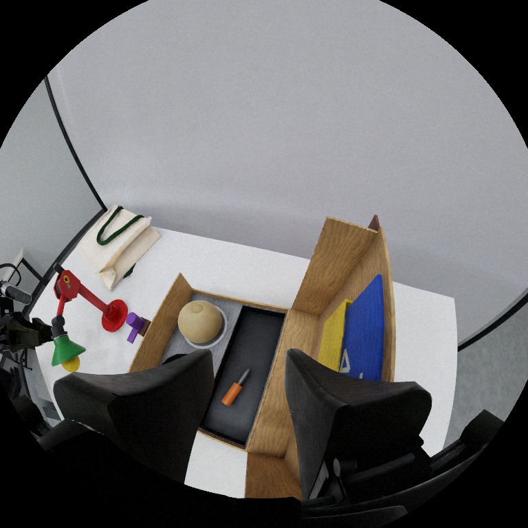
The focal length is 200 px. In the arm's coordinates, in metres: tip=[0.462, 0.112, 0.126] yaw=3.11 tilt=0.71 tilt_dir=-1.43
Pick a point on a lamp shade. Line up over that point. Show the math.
Lamp shade: pixel (59, 357)
Where the gripper would land: (277, 389)
Error right in the image ~ -0.308 m
Error up in the image ~ -0.024 m, ignoring height (the point only appears above the landing spot because of the viewpoint)
Image right, in the arm's axes = (cos(yaw), sin(yaw)) = (cos(3.11), sin(3.11)) = (-1.000, 0.032)
Image up, in the arm's axes = (-sin(yaw), cos(yaw)) = (-0.032, -1.000)
Move = error right * image right + error up * image up = -0.308 * (-1.000, 0.032) + (-0.024) * (-0.032, -1.000) = (0.309, 0.014) m
New position = tip + move = (0.462, 0.112) + (0.309, 0.014) = (0.771, 0.126) m
Distance to move = sqrt(0.309**2 + 0.014**2) = 0.309 m
Already lined up (within 0.02 m)? 0.309 >= 0.02, so no
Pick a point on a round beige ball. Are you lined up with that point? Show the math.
Round beige ball: pixel (192, 323)
Where the gripper would land: (277, 389)
Error right in the image ~ -0.114 m
Error up in the image ~ 0.083 m
Image right, in the arm's axes = (cos(yaw), sin(yaw)) = (cos(3.11), sin(3.11)) = (-1.000, 0.032)
Image up, in the arm's axes = (-sin(yaw), cos(yaw)) = (-0.032, -1.000)
Move = error right * image right + error up * image up = -0.114 * (-1.000, 0.032) + 0.083 * (-0.032, -1.000) = (0.111, -0.087) m
New position = tip + move = (0.462, 0.112) + (0.111, -0.087) = (0.573, 0.025) m
Distance to move = sqrt(0.111**2 + (-0.087)**2) = 0.141 m
Lined up (within 0.02 m)? 0.141 >= 0.02, so no
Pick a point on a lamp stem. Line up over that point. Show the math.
Lamp stem: pixel (66, 280)
Where the gripper would land: (277, 389)
Error right in the image ~ -0.377 m
Error up in the image ~ 0.113 m
Image right, in the arm's axes = (cos(yaw), sin(yaw)) = (cos(3.11), sin(3.11)) = (-1.000, 0.032)
Image up, in the arm's axes = (-sin(yaw), cos(yaw)) = (-0.032, -1.000)
Move = error right * image right + error up * image up = -0.377 * (-1.000, 0.032) + 0.113 * (-0.032, -1.000) = (0.373, -0.125) m
New position = tip + move = (0.462, 0.112) + (0.373, -0.125) = (0.835, -0.013) m
Distance to move = sqrt(0.373**2 + (-0.125)**2) = 0.393 m
Already lined up (within 0.02 m)? 0.393 >= 0.02, so no
